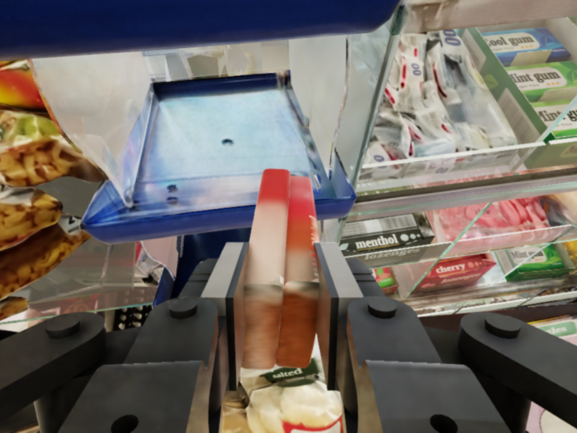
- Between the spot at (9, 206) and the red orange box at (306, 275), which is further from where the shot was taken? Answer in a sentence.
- As for the red orange box at (306, 275) and the spot at (9, 206), the farther away is the spot at (9, 206).
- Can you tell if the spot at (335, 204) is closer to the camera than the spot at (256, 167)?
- yes
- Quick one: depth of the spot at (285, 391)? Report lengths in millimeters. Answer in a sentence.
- Looking through the camera, the spot at (285, 391) is about 403 millimetres away.
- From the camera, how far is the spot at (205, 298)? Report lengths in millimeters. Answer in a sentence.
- From where the picture was taken, the spot at (205, 298) is about 70 millimetres away.
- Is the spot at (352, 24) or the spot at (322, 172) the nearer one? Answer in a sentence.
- In the depth comparison of the spot at (352, 24) and the spot at (322, 172), the closer one is the spot at (352, 24).
